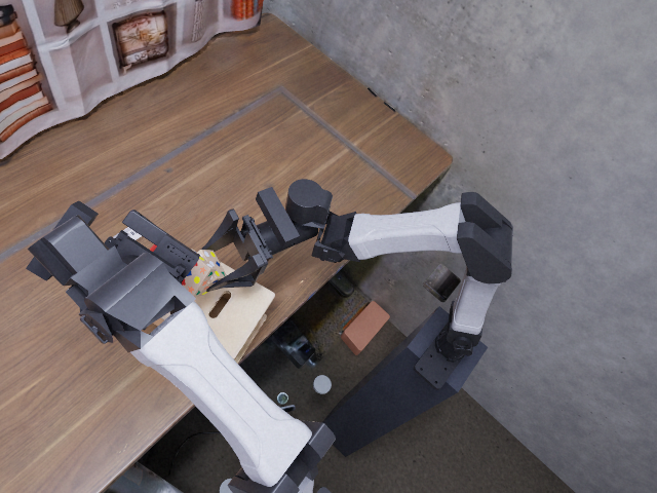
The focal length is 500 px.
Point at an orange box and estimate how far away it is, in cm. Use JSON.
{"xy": [361, 338], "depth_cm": 194.5}
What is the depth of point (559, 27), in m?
1.049
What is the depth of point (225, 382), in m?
0.460
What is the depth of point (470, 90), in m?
1.264
